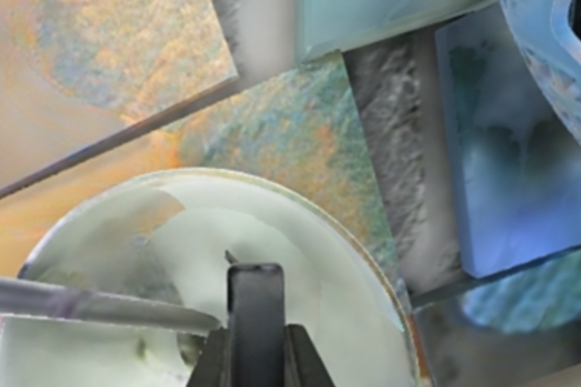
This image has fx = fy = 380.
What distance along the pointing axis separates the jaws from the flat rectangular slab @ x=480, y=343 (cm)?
3.9cm
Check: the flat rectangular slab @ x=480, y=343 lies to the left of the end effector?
no
